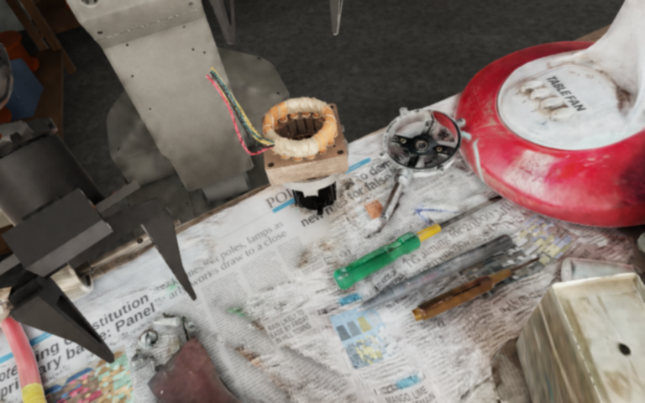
Guess how far the spot at column 409, row 369 is from the lens. Measure in cm. Format: JSON
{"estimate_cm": 36.8}

Guess how far the wound stator at column 322, row 154 is from the lens. Measure in cm. Format: JSON
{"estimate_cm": 41.4}

Guess how far the grey knurled punch at column 505, row 239 is from the lens. Measure in cm. Format: JSON
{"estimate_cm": 41.6}

Guess how far the amber screwdriver at column 457, row 295 is from the lens. Measure in cm. Format: JSON
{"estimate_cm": 38.5}

Guess how far the red handled pliers at column 20, row 355 is from the lens. Measure in cm. Format: JSON
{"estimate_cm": 40.1}

Guess how far the green handled screwdriver at column 340, row 278 is from the lens. Measure in cm. Format: JSON
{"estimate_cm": 40.8}

Which lies at a shorter distance from the camera: the spot at column 208, row 128 or the spot at column 271, row 207? Format: JSON
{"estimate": "spot at column 271, row 207"}

How far from the grey knurled punch at column 505, row 239 is the green handled screwdriver at column 340, row 278? Measure in cm. Format: JSON
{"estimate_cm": 15.2}

